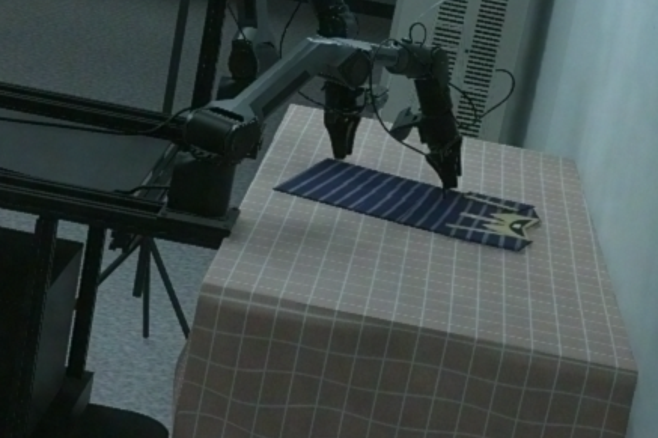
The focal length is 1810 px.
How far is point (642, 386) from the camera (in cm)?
241.4
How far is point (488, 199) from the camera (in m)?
3.190
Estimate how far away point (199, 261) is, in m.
5.045
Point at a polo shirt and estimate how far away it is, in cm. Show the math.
Location: (478, 225)
Opposite edges: (296, 175), (526, 229)
Apparent size = sqrt((526 - 296)^2 + (229 - 175)^2) = 236 px
True size: about 40.6 cm
Depth = focal length * true size / apparent size = 1810 * 40.6 / 236 = 311.4 cm
